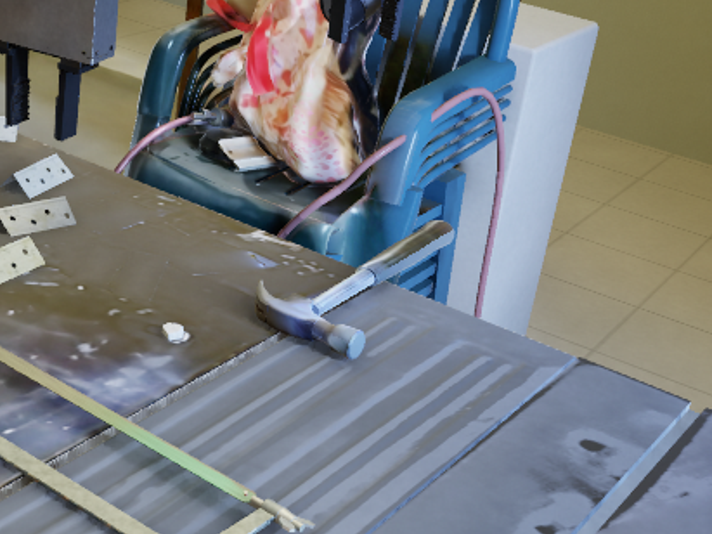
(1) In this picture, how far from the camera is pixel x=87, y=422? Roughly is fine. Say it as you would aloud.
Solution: one hundred one centimetres
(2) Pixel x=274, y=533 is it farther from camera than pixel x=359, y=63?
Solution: no
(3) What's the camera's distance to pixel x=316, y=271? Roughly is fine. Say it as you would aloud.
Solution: one hundred thirty-three centimetres
